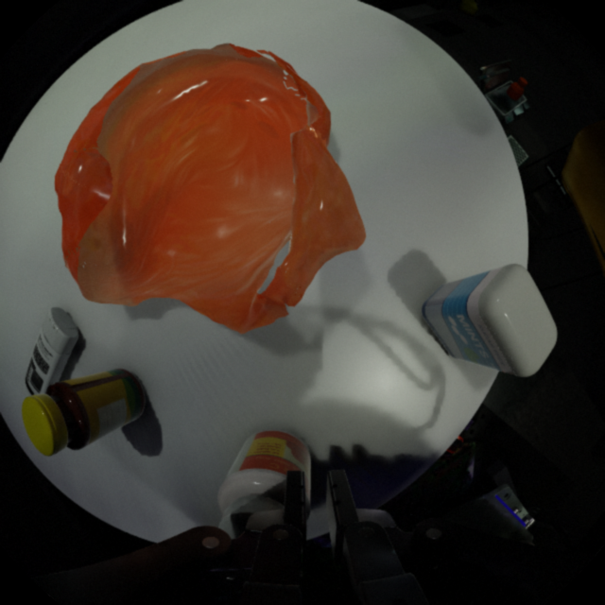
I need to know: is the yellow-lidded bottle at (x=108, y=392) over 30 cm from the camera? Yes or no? No
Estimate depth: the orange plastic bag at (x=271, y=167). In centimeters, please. 20.7 cm
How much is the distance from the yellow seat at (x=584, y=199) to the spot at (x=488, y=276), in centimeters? 96.3 cm
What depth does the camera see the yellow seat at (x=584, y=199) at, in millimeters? 478 mm
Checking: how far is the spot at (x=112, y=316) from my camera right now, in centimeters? 20.5 cm
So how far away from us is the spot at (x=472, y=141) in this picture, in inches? 8.1 in
